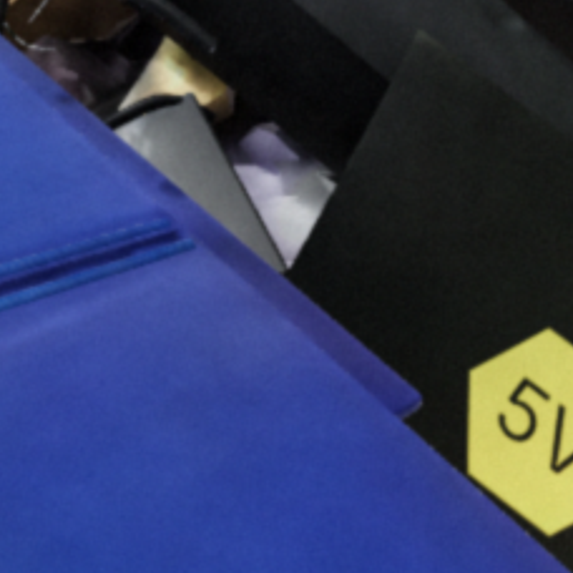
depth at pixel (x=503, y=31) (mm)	257
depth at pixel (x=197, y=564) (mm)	100
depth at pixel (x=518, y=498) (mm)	222
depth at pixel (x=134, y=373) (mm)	123
